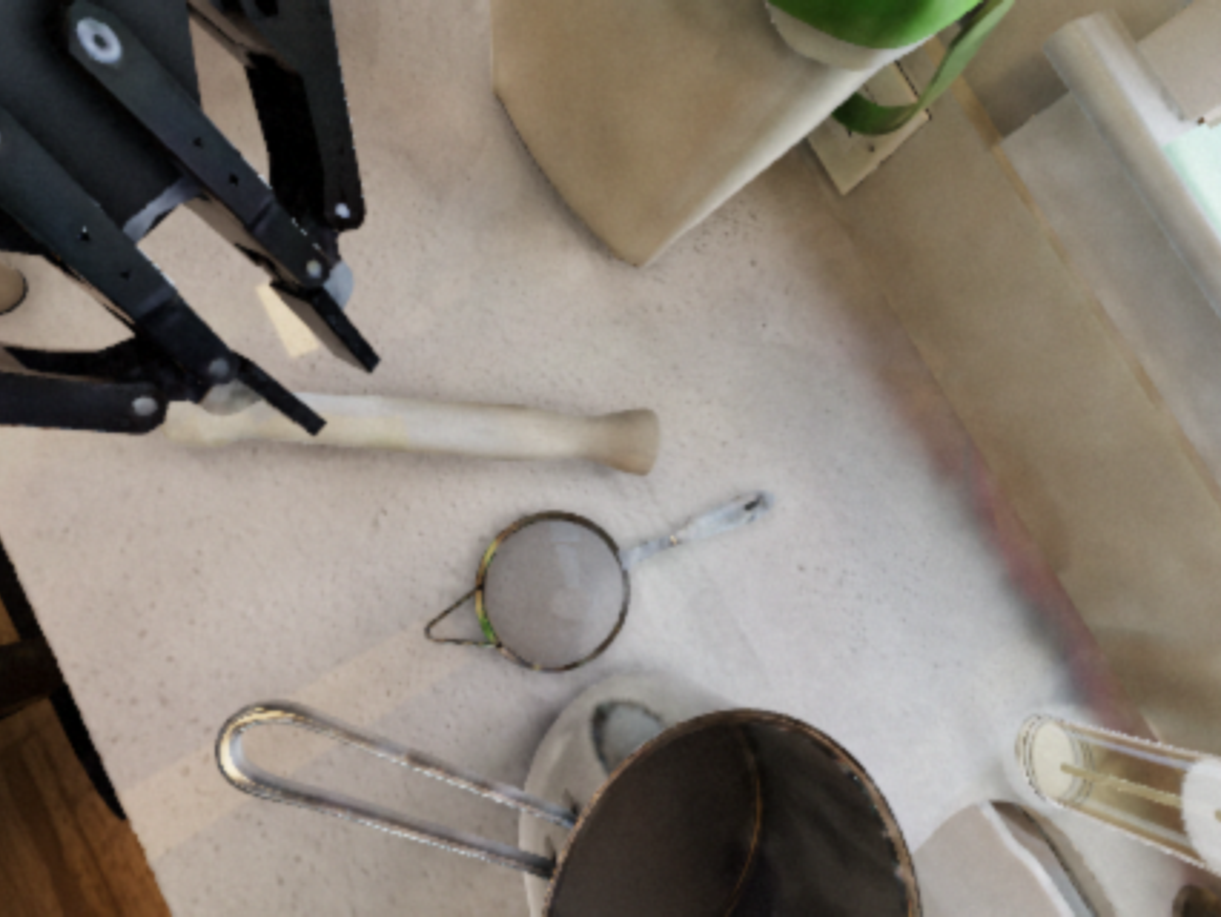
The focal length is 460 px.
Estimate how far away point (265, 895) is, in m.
0.240
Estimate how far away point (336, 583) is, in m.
0.273
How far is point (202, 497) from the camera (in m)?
0.267
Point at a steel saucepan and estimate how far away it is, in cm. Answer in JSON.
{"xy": [717, 795], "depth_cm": 29.0}
